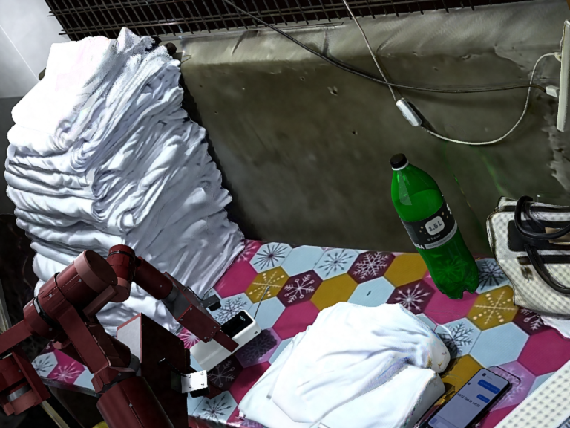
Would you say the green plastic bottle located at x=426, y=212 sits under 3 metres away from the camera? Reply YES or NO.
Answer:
YES
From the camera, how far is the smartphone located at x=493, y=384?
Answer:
1.79 metres
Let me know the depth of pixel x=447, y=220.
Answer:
1.91 metres
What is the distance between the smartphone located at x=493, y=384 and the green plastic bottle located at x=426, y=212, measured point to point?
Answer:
0.33 metres
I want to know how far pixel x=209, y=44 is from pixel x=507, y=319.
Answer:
0.86 metres
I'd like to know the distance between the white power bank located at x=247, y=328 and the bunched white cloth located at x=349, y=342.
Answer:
0.30 metres
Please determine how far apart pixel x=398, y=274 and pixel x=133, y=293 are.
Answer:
0.59 metres
